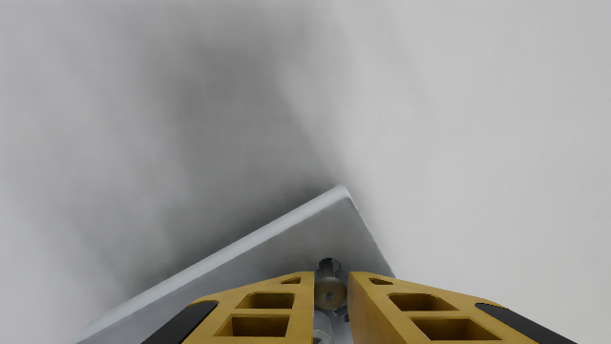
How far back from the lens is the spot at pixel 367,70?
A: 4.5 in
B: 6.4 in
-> A
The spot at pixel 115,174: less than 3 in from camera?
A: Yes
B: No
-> B
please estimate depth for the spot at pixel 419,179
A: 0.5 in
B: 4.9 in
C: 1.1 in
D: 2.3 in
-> B
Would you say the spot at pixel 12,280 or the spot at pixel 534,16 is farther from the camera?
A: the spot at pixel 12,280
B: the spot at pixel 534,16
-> A
